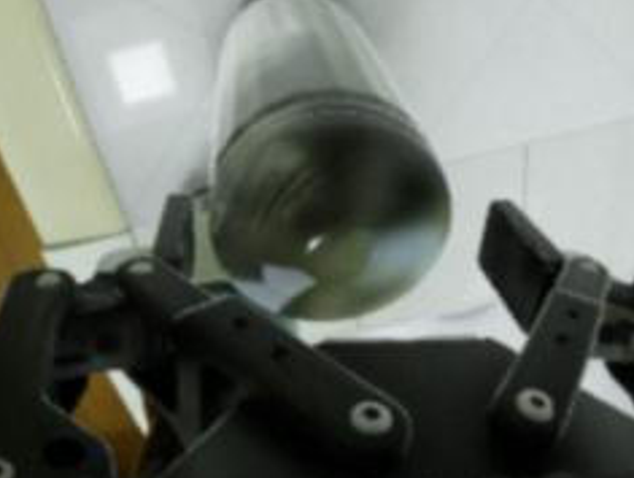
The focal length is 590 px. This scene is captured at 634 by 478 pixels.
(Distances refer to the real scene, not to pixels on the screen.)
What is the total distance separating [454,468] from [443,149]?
0.244m

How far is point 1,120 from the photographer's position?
25.9 cm

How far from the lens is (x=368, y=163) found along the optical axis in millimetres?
143

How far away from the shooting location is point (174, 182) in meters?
0.295

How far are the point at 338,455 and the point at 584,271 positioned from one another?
0.079 meters

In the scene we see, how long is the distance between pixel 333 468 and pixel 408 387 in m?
0.022

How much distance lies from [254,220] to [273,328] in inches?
2.31

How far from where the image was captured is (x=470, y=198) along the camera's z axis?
1.066 ft

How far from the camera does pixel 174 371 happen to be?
0.390 ft

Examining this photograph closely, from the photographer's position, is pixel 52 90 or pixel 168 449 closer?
pixel 168 449

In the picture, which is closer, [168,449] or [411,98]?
[168,449]

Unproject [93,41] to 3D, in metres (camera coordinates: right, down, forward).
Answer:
(-0.102, -0.091, 0.245)

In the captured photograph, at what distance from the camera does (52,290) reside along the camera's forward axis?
0.101 meters

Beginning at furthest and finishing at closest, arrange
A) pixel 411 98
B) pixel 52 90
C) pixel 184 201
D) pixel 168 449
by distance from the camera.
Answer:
1. pixel 411 98
2. pixel 52 90
3. pixel 168 449
4. pixel 184 201

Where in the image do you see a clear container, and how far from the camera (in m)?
[254,60], 0.184 m

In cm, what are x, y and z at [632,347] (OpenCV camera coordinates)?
(7.7, 2.7, 12.8)

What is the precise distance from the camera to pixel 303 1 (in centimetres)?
22.4

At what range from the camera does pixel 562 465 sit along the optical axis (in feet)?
0.257
